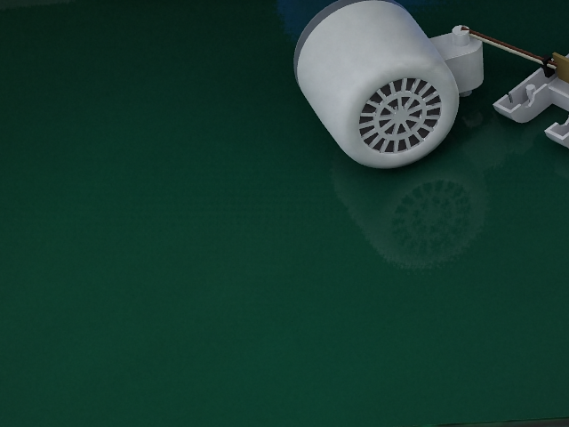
Looking through the camera, the point at (484,156) is about 107.8 cm away.
Looking through the camera, the point at (271,146) is about 112.0 cm away.
Looking through the camera, the point at (276,17) is about 118.8 cm away.
Looking through the camera, the point at (398,295) is about 102.9 cm away.
